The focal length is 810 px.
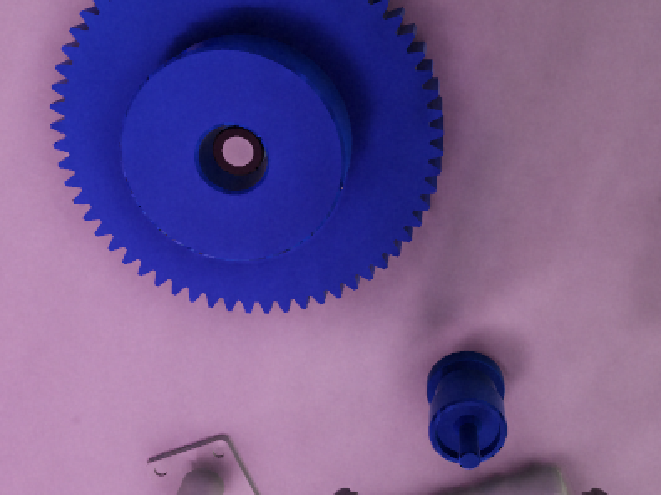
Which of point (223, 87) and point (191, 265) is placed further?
point (191, 265)

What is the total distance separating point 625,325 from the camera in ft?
0.483

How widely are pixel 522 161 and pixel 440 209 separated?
1.7 centimetres

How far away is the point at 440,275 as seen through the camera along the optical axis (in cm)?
14.7

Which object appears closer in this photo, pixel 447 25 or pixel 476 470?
pixel 447 25

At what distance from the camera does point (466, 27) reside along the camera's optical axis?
12.9cm

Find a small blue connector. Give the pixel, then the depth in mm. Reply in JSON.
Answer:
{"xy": [462, 418], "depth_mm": 143}

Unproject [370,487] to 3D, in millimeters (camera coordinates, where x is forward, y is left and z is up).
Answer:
(168, -9, -47)

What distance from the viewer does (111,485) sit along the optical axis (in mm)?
175

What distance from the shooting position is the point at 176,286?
0.144 m

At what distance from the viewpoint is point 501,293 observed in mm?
148

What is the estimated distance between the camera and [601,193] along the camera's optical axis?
13.7cm

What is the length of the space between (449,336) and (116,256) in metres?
0.062

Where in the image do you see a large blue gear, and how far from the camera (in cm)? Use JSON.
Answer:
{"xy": [136, 109], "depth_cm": 12.0}

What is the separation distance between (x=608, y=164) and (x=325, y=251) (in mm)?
51

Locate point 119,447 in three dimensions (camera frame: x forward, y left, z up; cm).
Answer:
(17.1, 4.0, -3.8)

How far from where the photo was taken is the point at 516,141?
0.444 feet

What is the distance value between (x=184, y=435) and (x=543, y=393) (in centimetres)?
7.0

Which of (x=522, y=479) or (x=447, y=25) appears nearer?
(x=447, y=25)
